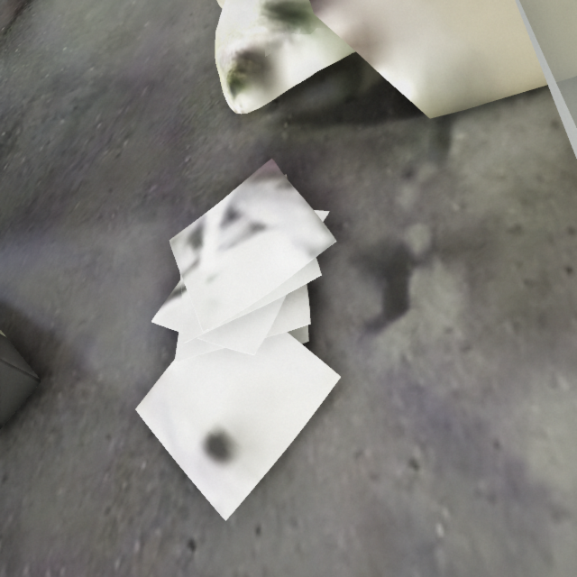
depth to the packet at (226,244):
22.3 cm
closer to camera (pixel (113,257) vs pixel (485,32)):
Pixel (485,32)
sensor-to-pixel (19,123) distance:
39.0 cm
